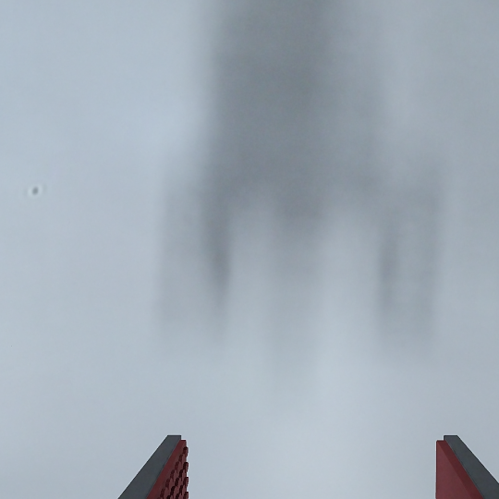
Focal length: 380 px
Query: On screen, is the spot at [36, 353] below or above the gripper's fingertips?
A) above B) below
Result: A
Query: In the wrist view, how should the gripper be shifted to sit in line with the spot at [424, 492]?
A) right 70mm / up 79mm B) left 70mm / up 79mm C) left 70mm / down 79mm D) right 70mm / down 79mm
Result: D
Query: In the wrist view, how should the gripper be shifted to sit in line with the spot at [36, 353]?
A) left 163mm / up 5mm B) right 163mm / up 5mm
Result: A
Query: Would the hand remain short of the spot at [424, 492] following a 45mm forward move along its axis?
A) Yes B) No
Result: A
